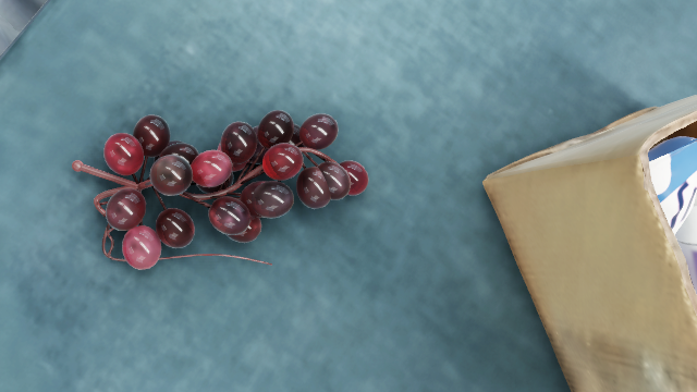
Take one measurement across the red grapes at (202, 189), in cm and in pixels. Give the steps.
True size ≈ 14.3 cm
Opposite edges: (98, 193), (368, 184)
Size in pixels = √((368 − 98)² + (193 − 184)²) = 270 px
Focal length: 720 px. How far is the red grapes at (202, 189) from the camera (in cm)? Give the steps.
Distance from the camera = focal length × true size / size in pixels = 720 × 14.3 / 270 = 38.1 cm
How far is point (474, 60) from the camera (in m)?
0.442
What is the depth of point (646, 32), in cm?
47.0
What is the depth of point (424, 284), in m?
0.426
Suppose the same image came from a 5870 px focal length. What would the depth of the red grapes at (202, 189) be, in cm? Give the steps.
Distance from the camera = focal length × true size / size in pixels = 5870 × 14.3 / 270 = 310.9 cm
